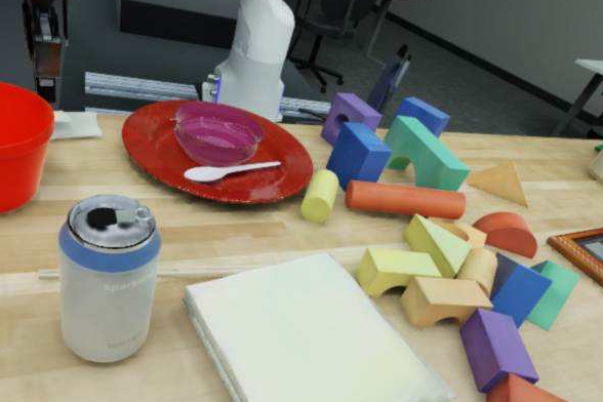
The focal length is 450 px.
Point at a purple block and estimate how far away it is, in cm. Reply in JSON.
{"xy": [497, 355], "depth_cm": 40.2}
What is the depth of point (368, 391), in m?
0.344
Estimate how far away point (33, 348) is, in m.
0.344
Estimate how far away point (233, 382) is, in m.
0.334
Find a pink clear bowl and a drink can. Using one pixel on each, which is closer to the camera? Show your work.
Pink clear bowl: pixel (205, 132), depth ~ 64.3 cm
Drink can: pixel (123, 266), depth ~ 27.9 cm
Comparison: 27.9 < 64.3
Answer: drink can
